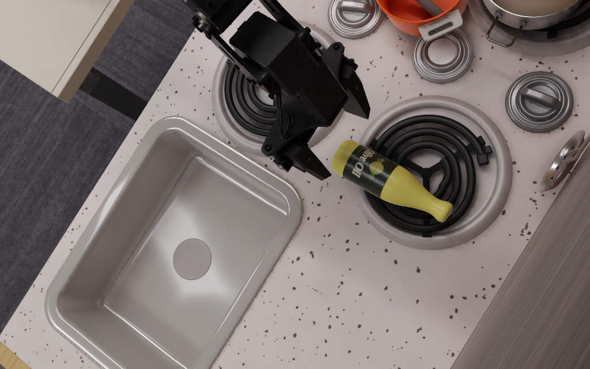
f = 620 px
**Question:** Depth reading at the yellow bottle at [379, 183]?
(a) 51cm
(b) 24cm
**Answer:** (a)

**Question:** What's the as-the-crow-flies distance from the silver slotted skimmer at [554, 169] to the spot at pixel [320, 249]?
(a) 21cm
(b) 36cm
**Answer:** (a)

**Question:** depth of the silver slotted skimmer at [554, 169]
(a) 50cm
(b) 76cm
**Answer:** (a)

**Question:** Depth to the spot at pixel [331, 85], please.
(a) 26cm
(b) 16cm
(c) 10cm
(d) 42cm
**Answer:** (d)

**Question:** Give me the depth of the knob at [548, 108].
(a) 115cm
(b) 53cm
(c) 250cm
**Answer:** (b)

**Question:** In terms of distance from the camera, does the spot at pixel [43, 129] exceed the spot at pixel [459, 314]?
(a) Yes
(b) No
**Answer:** (a)

